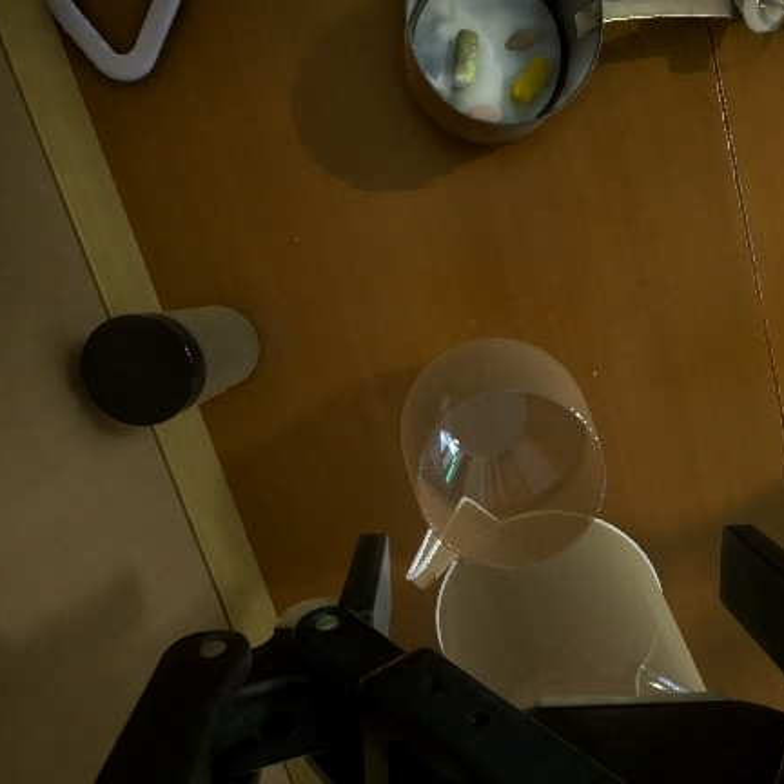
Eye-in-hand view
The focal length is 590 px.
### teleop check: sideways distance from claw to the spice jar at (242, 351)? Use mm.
The off-center distance of the spice jar at (242, 351) from the gripper centerline is 126 millimetres left.

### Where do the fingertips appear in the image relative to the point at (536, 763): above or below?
The fingertips appear above the point at (536, 763) in the image.

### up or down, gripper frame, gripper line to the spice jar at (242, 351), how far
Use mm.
Looking through the wrist camera, the vertical separation between the gripper's forward line and the spice jar at (242, 351) is 38 millimetres up.

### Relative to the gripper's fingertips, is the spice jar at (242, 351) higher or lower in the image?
The spice jar at (242, 351) is higher in the image.

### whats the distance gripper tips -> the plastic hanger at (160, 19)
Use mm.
The distance separating the plastic hanger at (160, 19) from the fingertips is 293 millimetres.

